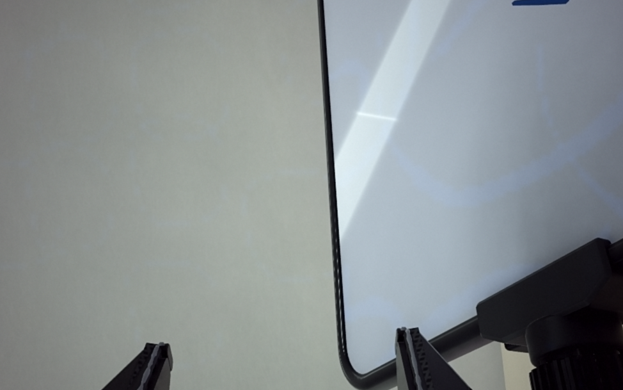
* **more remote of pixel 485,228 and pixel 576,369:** pixel 485,228
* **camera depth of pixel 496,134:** 139mm
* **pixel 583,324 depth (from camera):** 109mm
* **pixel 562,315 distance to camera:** 111mm
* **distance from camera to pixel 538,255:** 121mm
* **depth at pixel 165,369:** 106mm
